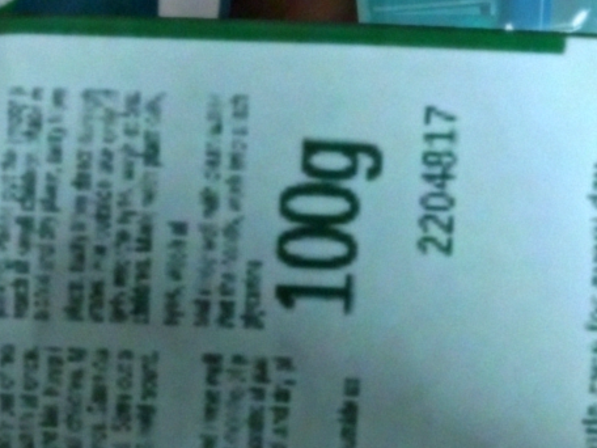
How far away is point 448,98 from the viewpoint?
0.084m

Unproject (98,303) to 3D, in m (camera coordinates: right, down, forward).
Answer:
(-0.012, 0.005, 0.083)

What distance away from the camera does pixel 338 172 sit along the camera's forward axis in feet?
0.274

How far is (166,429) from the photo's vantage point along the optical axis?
0.272 feet

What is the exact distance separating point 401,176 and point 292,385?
0.014 meters

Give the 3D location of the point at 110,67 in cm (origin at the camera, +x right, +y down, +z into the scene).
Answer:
(-1.2, -1.0, 8.4)

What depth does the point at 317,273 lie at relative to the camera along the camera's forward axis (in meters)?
0.083

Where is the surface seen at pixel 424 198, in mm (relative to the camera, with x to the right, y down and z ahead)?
(8, -2, 83)

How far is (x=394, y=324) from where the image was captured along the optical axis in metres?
0.083

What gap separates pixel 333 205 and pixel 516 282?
12 mm

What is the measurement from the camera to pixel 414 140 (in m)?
0.084

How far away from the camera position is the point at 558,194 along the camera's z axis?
0.275 ft

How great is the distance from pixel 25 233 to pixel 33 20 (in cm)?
1.3

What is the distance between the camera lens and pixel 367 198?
8.3cm

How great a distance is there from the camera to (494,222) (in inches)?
3.29

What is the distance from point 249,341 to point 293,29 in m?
0.019
